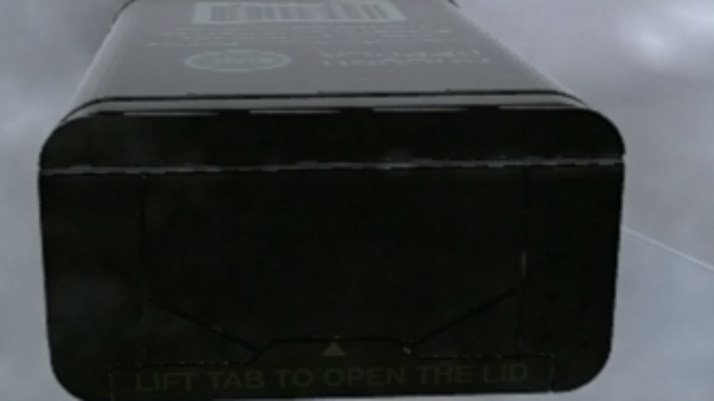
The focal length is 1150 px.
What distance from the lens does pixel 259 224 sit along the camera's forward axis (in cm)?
11.2

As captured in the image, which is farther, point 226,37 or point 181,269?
point 226,37

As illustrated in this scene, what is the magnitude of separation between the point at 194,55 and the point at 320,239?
3.3cm

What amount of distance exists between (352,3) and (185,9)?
26 millimetres

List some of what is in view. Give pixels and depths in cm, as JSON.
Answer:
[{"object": "spice tin", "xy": [241, 202], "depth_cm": 11.1}]

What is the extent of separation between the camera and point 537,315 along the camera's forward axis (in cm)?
11.8

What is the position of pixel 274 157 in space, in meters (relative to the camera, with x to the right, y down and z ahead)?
(-0.008, -0.004, 0.110)

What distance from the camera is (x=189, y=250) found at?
0.112 meters

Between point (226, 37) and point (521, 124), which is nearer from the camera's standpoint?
point (521, 124)

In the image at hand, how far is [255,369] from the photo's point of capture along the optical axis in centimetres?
11.7

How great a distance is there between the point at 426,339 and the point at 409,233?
0.012 m

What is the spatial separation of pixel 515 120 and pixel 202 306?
0.036m

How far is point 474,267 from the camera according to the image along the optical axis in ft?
0.381

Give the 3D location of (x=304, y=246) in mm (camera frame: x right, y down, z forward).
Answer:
(-5, 4, 113)

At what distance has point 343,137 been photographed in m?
0.110

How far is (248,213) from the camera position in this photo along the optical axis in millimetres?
112

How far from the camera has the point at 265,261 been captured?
113mm
